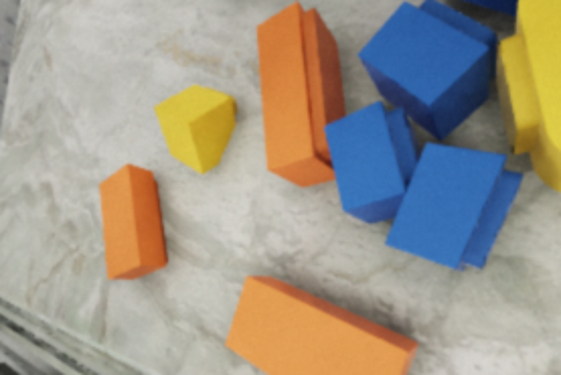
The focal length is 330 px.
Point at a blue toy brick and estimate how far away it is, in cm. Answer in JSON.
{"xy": [428, 45], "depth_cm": 9.8}
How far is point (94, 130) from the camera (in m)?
0.277
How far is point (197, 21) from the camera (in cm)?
21.2
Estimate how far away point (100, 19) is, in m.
0.291
